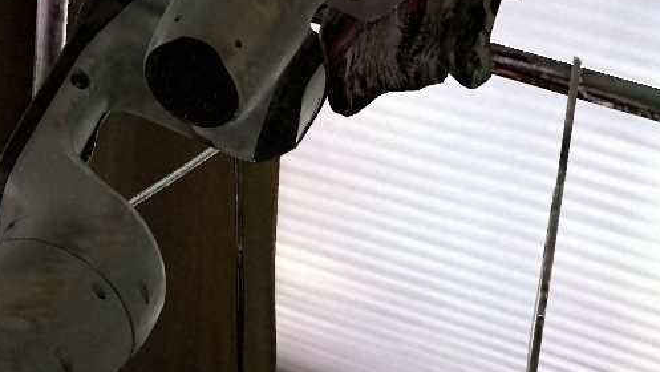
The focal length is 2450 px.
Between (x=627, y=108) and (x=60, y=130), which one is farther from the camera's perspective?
(x=627, y=108)

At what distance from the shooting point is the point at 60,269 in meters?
1.489

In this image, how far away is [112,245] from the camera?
1517 mm

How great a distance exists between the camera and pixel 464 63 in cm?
180.8

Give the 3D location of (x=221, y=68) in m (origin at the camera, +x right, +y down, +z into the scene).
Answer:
(-0.070, -0.076, 1.587)

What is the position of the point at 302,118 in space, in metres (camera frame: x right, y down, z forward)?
(-0.019, -0.046, 1.691)

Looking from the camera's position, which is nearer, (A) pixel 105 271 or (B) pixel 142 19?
(A) pixel 105 271

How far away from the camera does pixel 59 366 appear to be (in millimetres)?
1463

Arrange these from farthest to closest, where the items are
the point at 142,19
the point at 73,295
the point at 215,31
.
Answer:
the point at 142,19 → the point at 215,31 → the point at 73,295

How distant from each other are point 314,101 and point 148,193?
1.283 feet

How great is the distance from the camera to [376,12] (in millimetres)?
1712

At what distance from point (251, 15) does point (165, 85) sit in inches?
2.96

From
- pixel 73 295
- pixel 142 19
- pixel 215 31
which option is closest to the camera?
pixel 73 295

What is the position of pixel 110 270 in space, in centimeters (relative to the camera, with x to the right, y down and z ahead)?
(-13.4, 5.2, 150.6)

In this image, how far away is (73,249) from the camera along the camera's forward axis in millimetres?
1503

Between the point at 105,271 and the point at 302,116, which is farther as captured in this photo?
the point at 302,116

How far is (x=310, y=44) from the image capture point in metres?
1.668

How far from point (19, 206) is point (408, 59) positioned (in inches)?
15.10

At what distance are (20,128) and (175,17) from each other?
12.6cm

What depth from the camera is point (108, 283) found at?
1.502m

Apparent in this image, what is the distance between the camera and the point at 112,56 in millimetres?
1685

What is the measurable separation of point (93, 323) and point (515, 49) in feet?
1.520

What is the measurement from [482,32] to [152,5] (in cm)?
25.8
